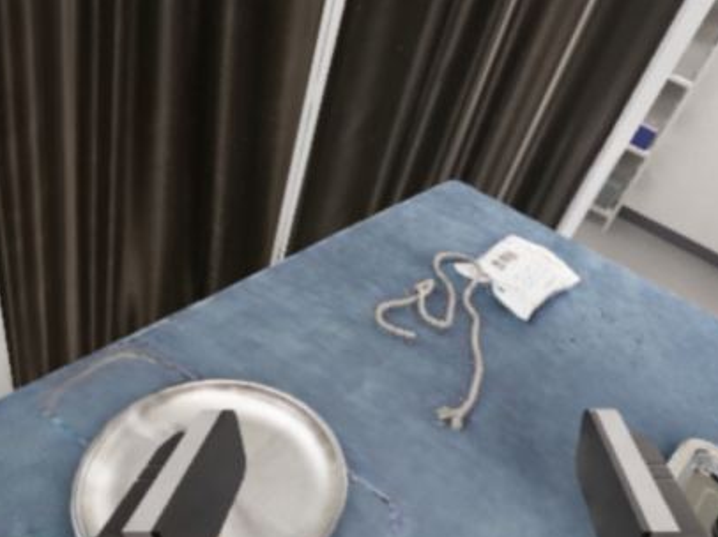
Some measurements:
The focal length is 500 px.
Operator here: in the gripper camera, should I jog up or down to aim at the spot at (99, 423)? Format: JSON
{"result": "down"}

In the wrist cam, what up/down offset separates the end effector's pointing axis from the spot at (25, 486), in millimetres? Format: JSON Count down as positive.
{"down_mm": 105}

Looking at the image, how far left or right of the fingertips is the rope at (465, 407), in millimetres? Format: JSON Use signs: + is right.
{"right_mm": 33}

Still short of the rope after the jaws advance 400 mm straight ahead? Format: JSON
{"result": false}

